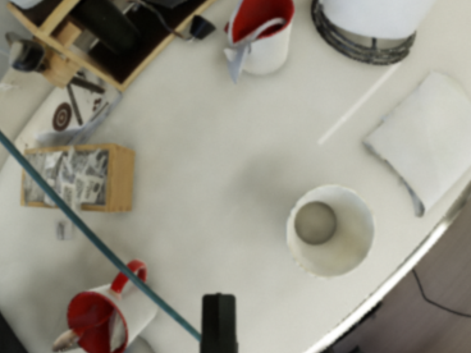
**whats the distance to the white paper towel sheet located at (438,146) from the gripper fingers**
Approx. 0.392 m.

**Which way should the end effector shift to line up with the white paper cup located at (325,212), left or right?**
Right.

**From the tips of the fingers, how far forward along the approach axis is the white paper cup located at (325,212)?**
Approx. 0.210 m.

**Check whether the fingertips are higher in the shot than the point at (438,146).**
No.

